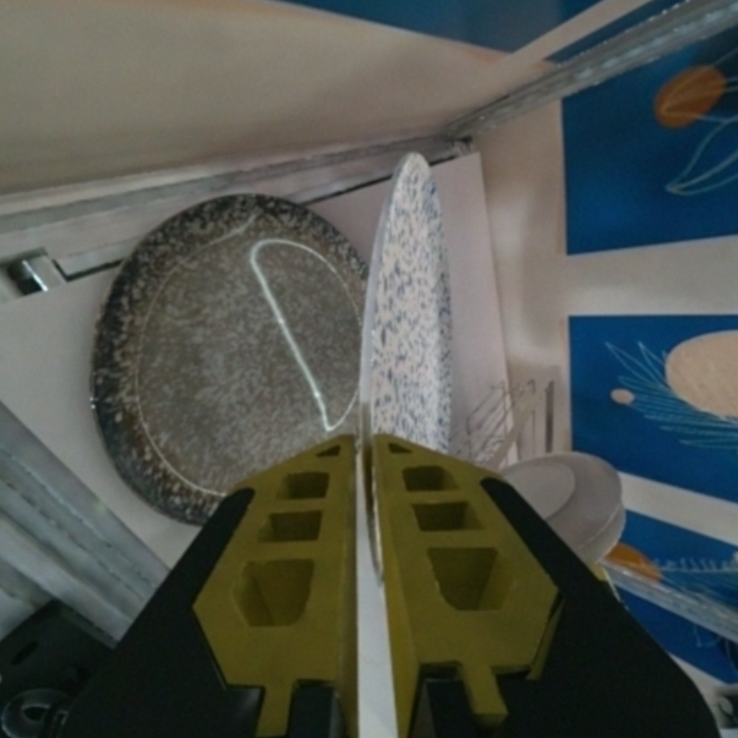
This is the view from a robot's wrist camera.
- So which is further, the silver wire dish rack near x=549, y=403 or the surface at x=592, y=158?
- the silver wire dish rack near x=549, y=403
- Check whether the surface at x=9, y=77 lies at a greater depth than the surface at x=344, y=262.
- no
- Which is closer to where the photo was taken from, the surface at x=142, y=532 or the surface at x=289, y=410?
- the surface at x=142, y=532
